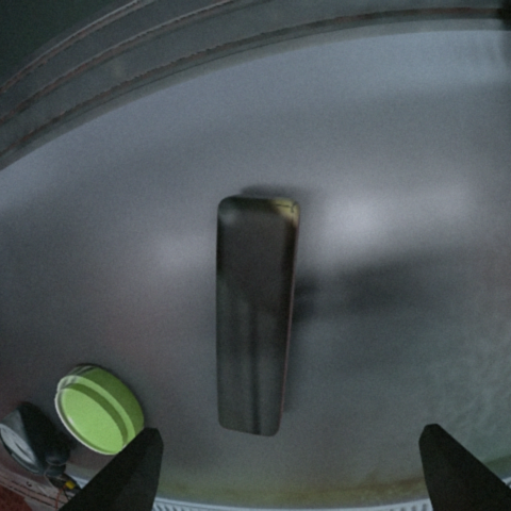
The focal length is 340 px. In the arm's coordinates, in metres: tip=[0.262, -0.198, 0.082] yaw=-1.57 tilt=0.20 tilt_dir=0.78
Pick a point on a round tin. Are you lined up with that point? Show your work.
Round tin: pixel (106, 414)
Spot straight below the gripper: (312, 308)
Offset right in the image ≈ -0.151 m
Offset up in the image ≈ -0.091 m
Image right, in the arm's axes = (cos(yaw), sin(yaw)) = (cos(-1.57), sin(-1.57)) = (0.001, -1.000)
Image up, in the arm's axes = (-sin(yaw), cos(yaw)) = (1.000, 0.001)
Move = offset right × image right + offset up × image up = -0.151 × (0.001, -1.000) + (-0.091) × (1.000, 0.001) = (-0.091, 0.151) m
Target = tip + move = (0.262, -0.198) + (-0.091, 0.151) = (0.171, -0.047) m
Distance to move = √((-0.091)² + 0.151²) = 0.176 m
Lined up (within 0.02 m)? 0.176 ≥ 0.02, so no
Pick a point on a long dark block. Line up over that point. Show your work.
Long dark block: pixel (243, 374)
Spot straight below the gripper: (312, 308)
Offset right in the image ≈ -0.038 m
Offset up in the image ≈ -0.032 m
Image right, in the arm's axes = (cos(yaw), sin(yaw)) = (cos(-1.57), sin(-1.57)) = (0.001, -1.000)
Image up, in the arm's axes = (-sin(yaw), cos(yaw)) = (1.000, 0.001)
Move = offset right × image right + offset up × image up = -0.038 × (0.001, -1.000) + (-0.032) × (1.000, 0.001) = (-0.032, 0.038) m
Target = tip + move = (0.262, -0.198) + (-0.032, 0.038) = (0.230, -0.160) m
Distance to move = √((-0.032)² + 0.038²) = 0.050 m
Lined up before moving (within 0.02 m)? 0.050 ≥ 0.02, so no
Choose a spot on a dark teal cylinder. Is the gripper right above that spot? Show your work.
Dark teal cylinder: pixel (50, 450)
Spot straight below the gripper: (312, 308)
Offset right in the image ≈ -0.259 m
Offset up in the image ≈ -0.178 m
Image right, in the arm's axes = (cos(yaw), sin(yaw)) = (cos(-1.57), sin(-1.57)) = (0.001, -1.000)
Image up, in the arm's axes = (-sin(yaw), cos(yaw)) = (1.000, 0.001)
Move = offset right × image right + offset up × image up = -0.259 × (0.001, -1.000) + (-0.178) × (1.000, 0.001) = (-0.178, 0.259) m
Target = tip + move = (0.262, -0.198) + (-0.178, 0.259) = (0.084, 0.061) m
Distance to move = √((-0.178)² + 0.259²) = 0.314 m
Lined up (within 0.02 m)? 0.314 ≥ 0.02, so no
